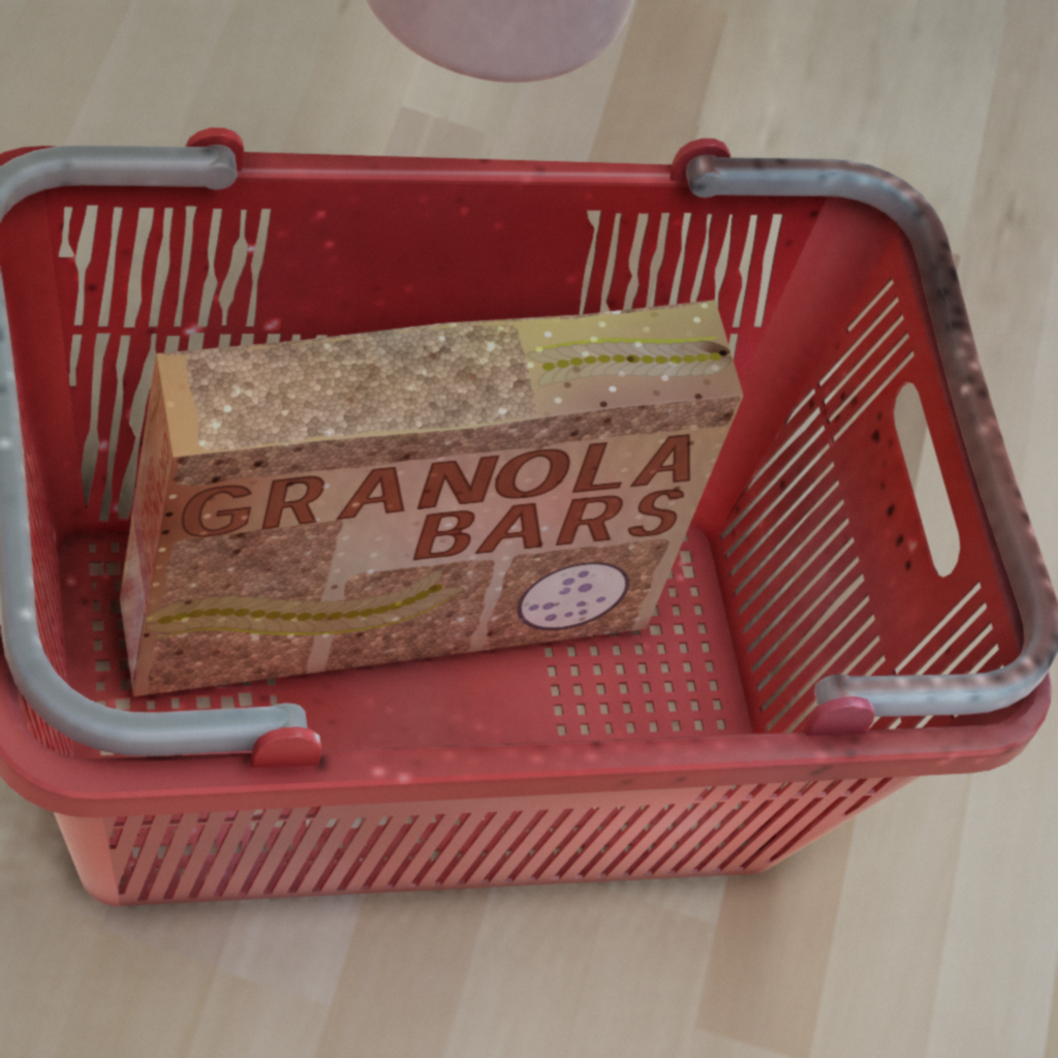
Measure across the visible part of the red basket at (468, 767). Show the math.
Actual size ≈ 20.7 cm
Opposite edges: (529, 160), (529, 885)
Apparent size = 885 - 160 = 725 px
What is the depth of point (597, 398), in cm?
79.3
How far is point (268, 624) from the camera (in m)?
0.836
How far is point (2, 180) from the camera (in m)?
0.764
